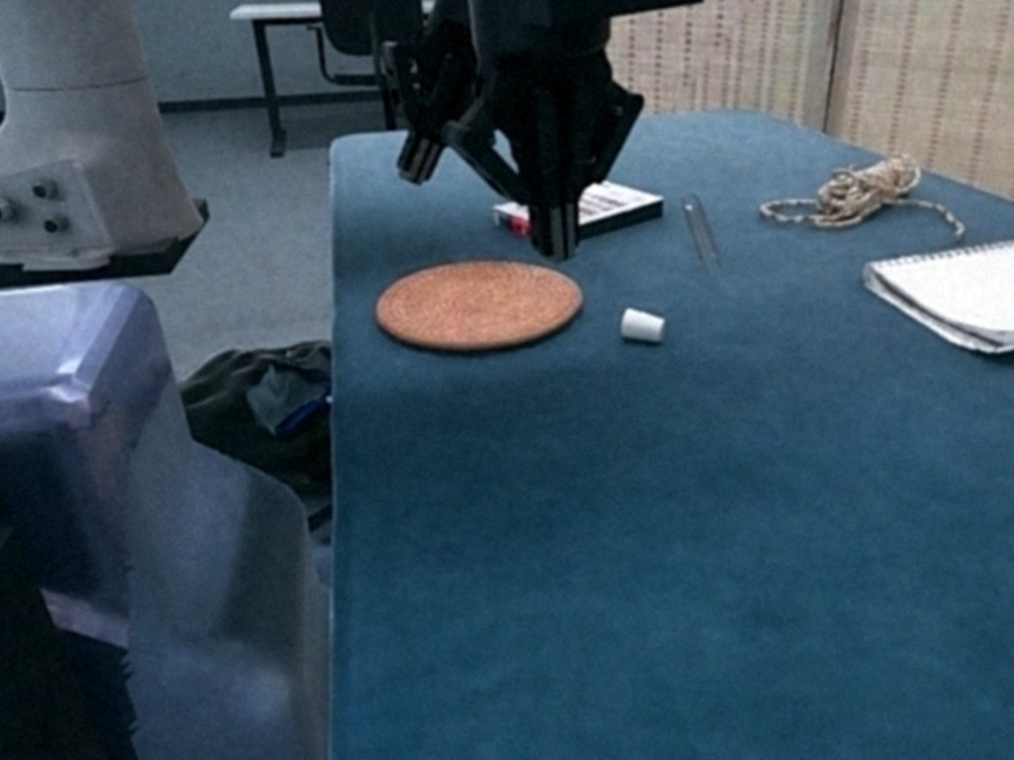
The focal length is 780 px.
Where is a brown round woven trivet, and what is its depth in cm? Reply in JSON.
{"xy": [540, 294], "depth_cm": 61.2}
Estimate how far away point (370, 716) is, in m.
0.282
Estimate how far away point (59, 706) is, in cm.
40.7
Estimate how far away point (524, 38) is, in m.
0.392
